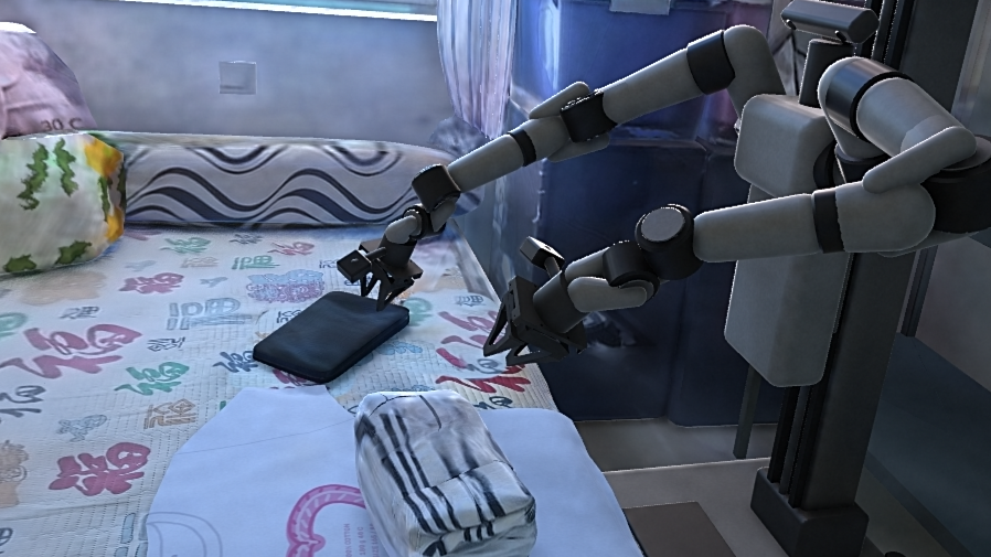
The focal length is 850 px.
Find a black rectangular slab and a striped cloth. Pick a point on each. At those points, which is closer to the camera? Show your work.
Black rectangular slab: pixel (333, 351), depth ~ 145.2 cm
Striped cloth: pixel (440, 549), depth ~ 92.1 cm
Depths: 92.1 < 145.2
Closer to the camera: striped cloth
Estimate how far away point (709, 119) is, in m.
2.024
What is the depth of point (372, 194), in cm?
209.2
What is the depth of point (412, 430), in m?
1.034
